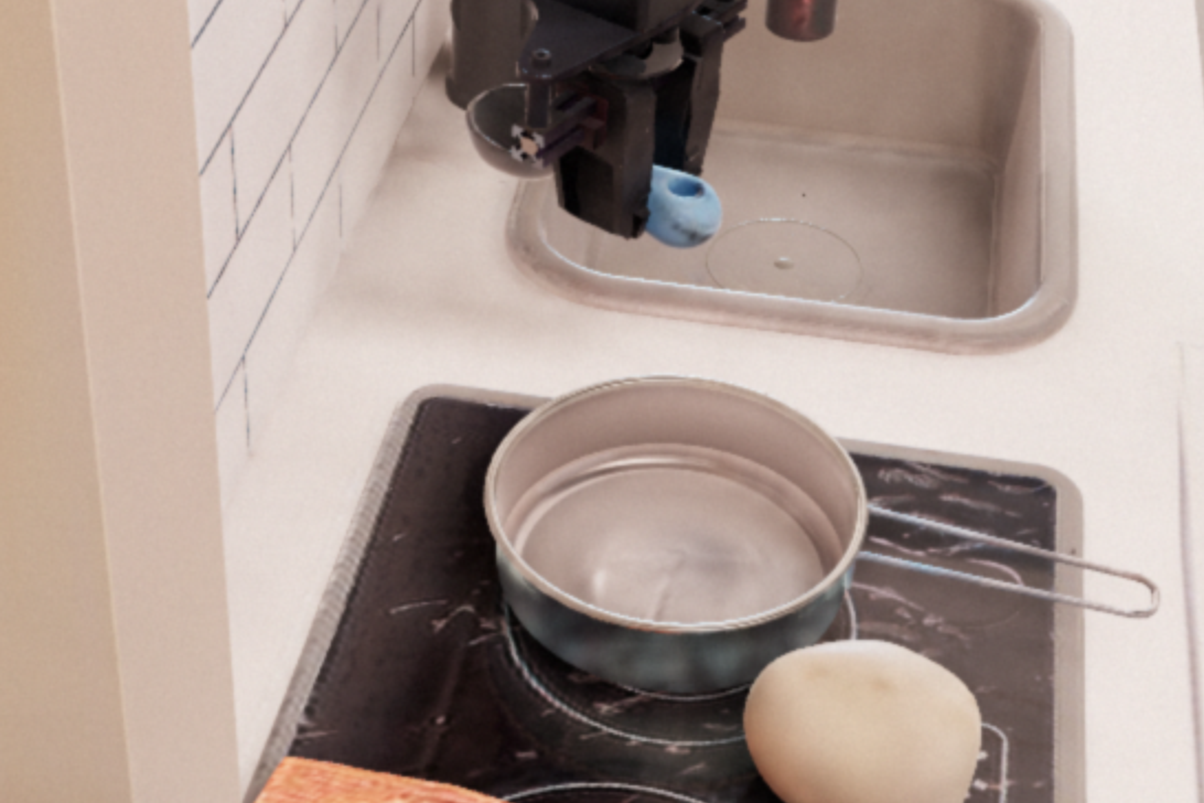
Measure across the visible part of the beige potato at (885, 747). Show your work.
True size ~ 5.4 cm
Edge pixels: (754, 681), (967, 788)
Size in pixels = sqrt((967 - 754)**2 + (788 - 681)**2) = 238 px
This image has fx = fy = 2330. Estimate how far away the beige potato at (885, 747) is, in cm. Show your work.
Depth = focal length * true size / size in pixels = 2330 * 5.4 / 238 = 52.9 cm
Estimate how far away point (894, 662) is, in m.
0.542
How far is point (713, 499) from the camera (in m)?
0.642
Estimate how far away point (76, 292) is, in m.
0.302
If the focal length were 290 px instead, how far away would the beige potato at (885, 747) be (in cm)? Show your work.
Depth = focal length * true size / size in pixels = 290 * 5.4 / 238 = 6.6 cm
